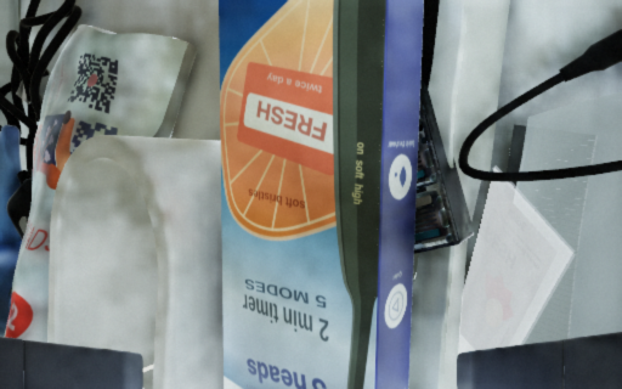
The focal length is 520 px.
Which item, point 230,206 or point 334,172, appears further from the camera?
point 230,206

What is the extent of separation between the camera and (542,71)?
18.9cm

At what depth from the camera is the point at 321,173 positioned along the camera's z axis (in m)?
0.170

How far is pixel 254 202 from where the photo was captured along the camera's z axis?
0.199m

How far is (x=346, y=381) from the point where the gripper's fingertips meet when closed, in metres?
0.033

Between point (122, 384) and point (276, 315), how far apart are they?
0.076 metres

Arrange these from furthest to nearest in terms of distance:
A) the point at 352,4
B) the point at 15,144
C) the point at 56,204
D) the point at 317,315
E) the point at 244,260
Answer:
1. the point at 15,144
2. the point at 56,204
3. the point at 244,260
4. the point at 317,315
5. the point at 352,4

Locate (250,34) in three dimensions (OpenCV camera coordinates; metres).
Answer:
(-0.022, -0.059, 0.192)

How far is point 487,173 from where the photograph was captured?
15.8 cm

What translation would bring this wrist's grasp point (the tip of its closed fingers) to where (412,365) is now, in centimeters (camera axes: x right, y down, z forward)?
(3.9, 1.3, 4.3)

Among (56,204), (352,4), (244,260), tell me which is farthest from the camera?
(56,204)

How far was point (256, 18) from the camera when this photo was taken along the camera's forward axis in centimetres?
18.8

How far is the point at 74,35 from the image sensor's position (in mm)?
351

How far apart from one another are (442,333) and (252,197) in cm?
8.5

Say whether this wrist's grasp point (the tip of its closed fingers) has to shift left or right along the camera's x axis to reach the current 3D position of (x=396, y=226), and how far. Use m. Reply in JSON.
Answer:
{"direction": "right", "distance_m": 0.030}

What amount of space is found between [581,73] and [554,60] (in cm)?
2.3

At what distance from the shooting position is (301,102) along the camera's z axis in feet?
0.571

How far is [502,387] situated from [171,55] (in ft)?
0.885

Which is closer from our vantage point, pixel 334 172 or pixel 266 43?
pixel 334 172

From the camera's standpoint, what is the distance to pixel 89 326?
1.009 ft

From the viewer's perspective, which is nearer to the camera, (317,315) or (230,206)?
(317,315)

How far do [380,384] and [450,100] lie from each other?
93 millimetres

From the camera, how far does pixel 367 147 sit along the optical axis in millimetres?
154

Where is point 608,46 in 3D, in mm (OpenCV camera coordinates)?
(91, -45, 159)

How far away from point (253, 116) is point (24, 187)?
0.970ft

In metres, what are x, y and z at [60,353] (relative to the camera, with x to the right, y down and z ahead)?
(-0.049, 0.031, 0.102)

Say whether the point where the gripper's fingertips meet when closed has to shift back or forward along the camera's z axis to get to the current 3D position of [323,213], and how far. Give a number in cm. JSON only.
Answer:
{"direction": "forward", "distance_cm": 2.8}
